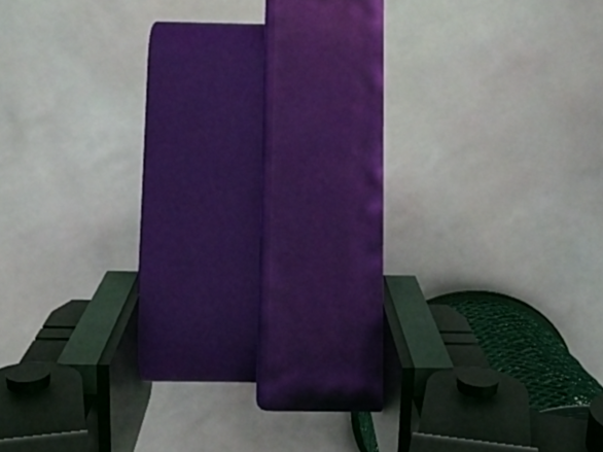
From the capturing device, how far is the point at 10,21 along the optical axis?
0.948ft

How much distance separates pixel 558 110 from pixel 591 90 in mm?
14

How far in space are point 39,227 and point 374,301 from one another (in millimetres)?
196

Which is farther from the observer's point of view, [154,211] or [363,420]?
[363,420]

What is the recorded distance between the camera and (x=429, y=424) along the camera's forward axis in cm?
10.4

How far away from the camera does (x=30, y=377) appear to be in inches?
4.31

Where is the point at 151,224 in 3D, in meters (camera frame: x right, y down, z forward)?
(-0.023, 0.000, 0.142)

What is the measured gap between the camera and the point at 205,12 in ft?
0.971

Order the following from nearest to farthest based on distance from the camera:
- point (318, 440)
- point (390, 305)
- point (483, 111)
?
1. point (390, 305)
2. point (483, 111)
3. point (318, 440)

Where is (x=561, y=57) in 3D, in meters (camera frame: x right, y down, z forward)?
(0.089, -0.058, 0.316)

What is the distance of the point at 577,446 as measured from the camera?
110 mm

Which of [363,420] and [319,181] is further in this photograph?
[363,420]

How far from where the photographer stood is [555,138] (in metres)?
0.325

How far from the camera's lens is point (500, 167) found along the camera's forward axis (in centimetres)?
32.6

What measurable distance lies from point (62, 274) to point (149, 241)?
0.604 ft

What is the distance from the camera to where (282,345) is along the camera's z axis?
13.9 cm

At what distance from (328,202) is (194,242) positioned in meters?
0.021
